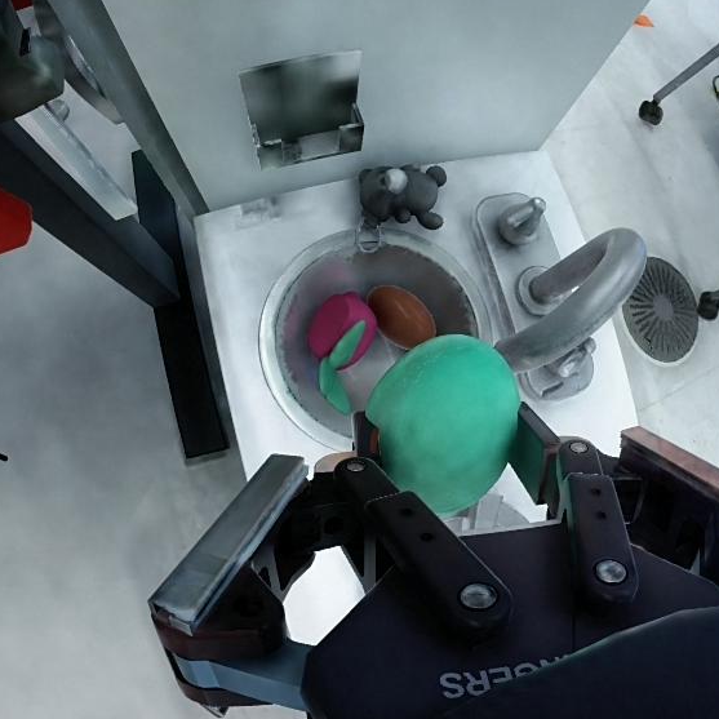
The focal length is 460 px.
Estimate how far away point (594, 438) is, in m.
0.305
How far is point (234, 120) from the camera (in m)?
0.239
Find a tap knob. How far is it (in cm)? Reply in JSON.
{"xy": [519, 217], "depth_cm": 26.9}
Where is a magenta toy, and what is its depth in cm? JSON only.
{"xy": [342, 331], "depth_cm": 32.1}
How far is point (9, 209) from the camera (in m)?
0.213
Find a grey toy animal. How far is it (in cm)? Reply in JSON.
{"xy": [404, 185], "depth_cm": 29.6}
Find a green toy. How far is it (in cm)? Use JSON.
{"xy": [427, 429], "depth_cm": 13.4}
